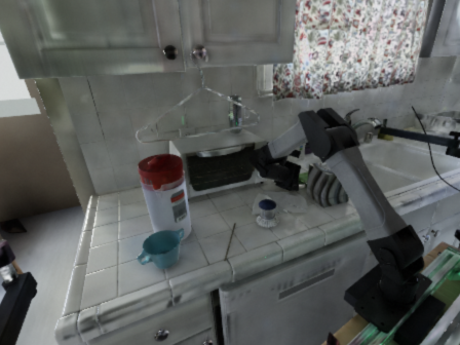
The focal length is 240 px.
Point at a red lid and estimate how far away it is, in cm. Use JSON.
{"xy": [160, 174], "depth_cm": 61.4}
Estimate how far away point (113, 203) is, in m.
0.945
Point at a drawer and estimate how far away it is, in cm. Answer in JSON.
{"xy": [175, 317], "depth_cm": 61.7}
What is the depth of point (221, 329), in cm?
72.8
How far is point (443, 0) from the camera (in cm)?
141.6
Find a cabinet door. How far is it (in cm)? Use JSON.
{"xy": [227, 10], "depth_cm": 67.9}
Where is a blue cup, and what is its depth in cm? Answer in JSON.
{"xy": [166, 248], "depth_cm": 68.5}
